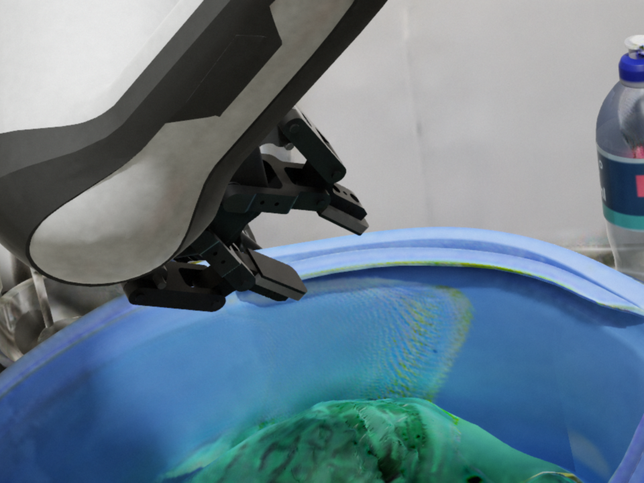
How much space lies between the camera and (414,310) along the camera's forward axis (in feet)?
4.730

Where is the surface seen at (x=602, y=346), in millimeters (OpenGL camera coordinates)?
(167, -62, -1391)

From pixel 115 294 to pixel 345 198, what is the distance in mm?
500

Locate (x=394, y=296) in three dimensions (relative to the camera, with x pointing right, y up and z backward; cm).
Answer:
(4.5, -3.3, -143.4)

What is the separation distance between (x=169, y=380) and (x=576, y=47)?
370 mm

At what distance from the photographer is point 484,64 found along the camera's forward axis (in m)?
1.598

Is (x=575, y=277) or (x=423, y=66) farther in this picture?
(x=423, y=66)

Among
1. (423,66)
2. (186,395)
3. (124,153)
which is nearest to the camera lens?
(124,153)

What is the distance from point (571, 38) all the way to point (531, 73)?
37mm

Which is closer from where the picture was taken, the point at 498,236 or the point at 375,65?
the point at 498,236

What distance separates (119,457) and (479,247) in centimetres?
26.7

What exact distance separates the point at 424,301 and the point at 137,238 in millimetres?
503

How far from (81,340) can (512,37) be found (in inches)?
15.10

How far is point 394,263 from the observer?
140.5 cm

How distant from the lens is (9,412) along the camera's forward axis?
1404mm

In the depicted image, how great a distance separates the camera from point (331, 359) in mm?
1476

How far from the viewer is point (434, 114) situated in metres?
1.619

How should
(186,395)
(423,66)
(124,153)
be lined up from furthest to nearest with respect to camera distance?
(423,66) > (186,395) > (124,153)

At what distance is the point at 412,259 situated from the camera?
1402 millimetres

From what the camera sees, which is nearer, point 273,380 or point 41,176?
point 41,176

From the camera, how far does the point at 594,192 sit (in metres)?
1.634

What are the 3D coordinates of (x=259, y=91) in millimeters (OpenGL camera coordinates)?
(-24, 58, -903)

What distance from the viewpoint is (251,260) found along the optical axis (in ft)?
4.075
